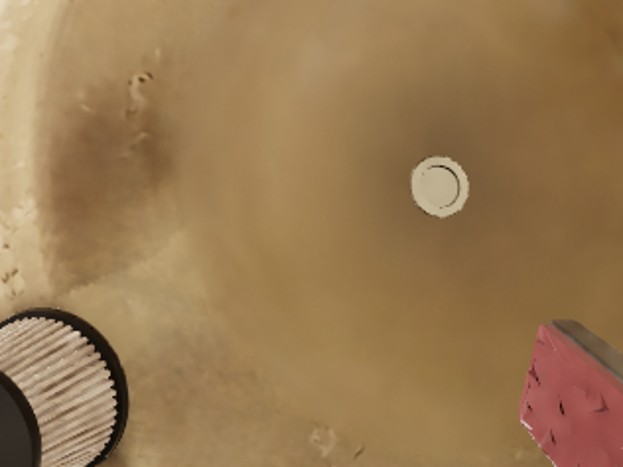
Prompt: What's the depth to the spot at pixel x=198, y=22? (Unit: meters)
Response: 0.298 m

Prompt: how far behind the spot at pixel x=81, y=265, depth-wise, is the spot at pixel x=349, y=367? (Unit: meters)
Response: 0.131 m

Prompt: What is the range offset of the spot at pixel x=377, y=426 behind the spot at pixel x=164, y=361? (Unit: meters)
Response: 0.071 m

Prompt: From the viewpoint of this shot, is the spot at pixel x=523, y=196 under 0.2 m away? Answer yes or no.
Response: no

